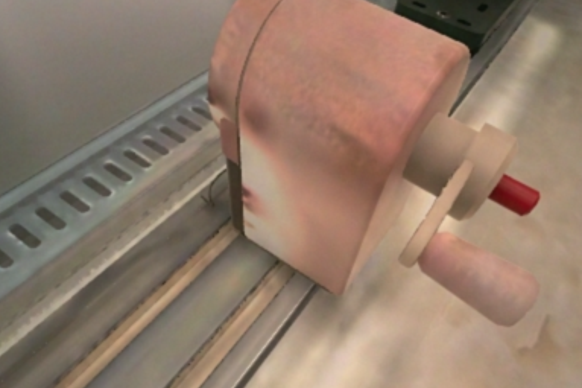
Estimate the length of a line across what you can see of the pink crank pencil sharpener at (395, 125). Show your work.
True size ~ 8.9 cm
Edges: (323, 288), (437, 32)
Apparent size = sqrt((437 - 323)**2 + (288 - 32)**2) = 280 px
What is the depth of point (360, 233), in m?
0.115
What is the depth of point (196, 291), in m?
0.149
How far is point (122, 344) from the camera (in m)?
0.143
